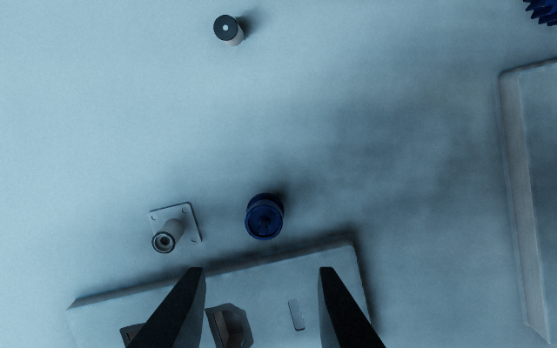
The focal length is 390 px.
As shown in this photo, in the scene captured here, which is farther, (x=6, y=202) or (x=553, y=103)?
(x=6, y=202)

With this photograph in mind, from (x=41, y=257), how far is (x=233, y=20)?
0.400 ft

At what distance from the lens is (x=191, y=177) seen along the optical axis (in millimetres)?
151

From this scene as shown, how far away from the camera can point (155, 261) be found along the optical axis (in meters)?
0.16

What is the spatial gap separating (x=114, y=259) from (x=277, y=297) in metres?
0.07

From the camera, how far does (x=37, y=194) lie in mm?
153

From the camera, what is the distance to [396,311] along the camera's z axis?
0.16 meters

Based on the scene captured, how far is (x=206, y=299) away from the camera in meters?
0.15

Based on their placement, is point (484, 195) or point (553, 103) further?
point (484, 195)

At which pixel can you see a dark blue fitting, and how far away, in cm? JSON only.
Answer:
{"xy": [260, 216], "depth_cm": 14.0}

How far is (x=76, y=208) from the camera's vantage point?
0.15m

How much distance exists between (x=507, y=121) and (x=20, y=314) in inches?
8.18

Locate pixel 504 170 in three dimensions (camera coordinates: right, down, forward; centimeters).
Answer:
(8.6, -0.2, 15.0)

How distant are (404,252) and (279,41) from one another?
95mm

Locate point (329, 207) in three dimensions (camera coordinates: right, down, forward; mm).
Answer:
(20, 13, 153)

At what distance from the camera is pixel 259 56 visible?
0.463 feet

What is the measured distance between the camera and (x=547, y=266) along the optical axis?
0.471 feet
